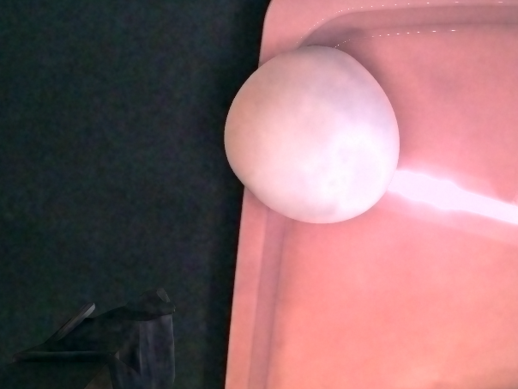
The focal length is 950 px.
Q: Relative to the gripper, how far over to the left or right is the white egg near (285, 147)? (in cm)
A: left: 1 centimetre
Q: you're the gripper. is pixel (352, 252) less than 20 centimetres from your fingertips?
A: yes
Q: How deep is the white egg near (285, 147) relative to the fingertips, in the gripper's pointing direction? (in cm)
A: 6 centimetres
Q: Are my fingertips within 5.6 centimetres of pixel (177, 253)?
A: no
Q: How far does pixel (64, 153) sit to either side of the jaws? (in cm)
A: left: 6 centimetres
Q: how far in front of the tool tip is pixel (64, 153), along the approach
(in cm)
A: 9 centimetres
